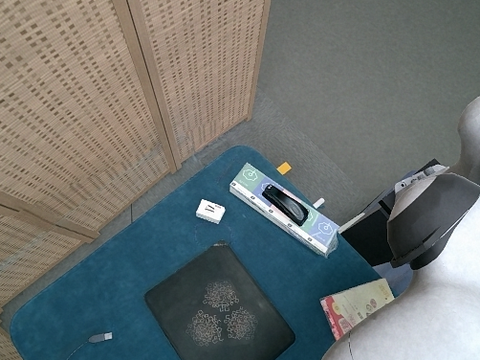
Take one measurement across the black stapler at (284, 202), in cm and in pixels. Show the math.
Actual size ≈ 11.8 cm
Edges: (264, 188), (306, 219)
Size in pixels = sqrt((306 - 264)^2 + (219 - 188)^2) = 52 px
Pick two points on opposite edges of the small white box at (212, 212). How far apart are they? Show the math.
Actual size ≈ 6.1 cm
Edges: (198, 207), (222, 216)
Size in pixels = sqrt((222 - 198)^2 + (216 - 207)^2) = 26 px
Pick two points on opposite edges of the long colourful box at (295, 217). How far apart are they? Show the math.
Actual size ≈ 29.1 cm
Edges: (236, 176), (337, 246)
Size in pixels = sqrt((337 - 236)^2 + (246 - 176)^2) = 123 px
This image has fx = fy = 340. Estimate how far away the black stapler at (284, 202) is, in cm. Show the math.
Depth = focal length * actual size / size in pixels = 340 * 11.8 / 52 = 77.2 cm
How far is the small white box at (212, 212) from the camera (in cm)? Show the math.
Depth = focal length * actual size / size in pixels = 340 * 6.1 / 26 = 79.8 cm
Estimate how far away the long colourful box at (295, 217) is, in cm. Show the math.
Depth = focal length * actual size / size in pixels = 340 * 29.1 / 123 = 80.4 cm
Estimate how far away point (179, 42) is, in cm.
99.1
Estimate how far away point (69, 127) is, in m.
0.917
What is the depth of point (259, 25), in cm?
119.7
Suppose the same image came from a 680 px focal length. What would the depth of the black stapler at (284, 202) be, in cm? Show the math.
Depth = focal length * actual size / size in pixels = 680 * 11.8 / 52 = 154.3 cm
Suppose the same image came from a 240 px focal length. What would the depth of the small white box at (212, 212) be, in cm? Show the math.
Depth = focal length * actual size / size in pixels = 240 * 6.1 / 26 = 56.3 cm
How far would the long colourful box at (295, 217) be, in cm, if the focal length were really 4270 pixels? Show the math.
Depth = focal length * actual size / size in pixels = 4270 * 29.1 / 123 = 1010.2 cm
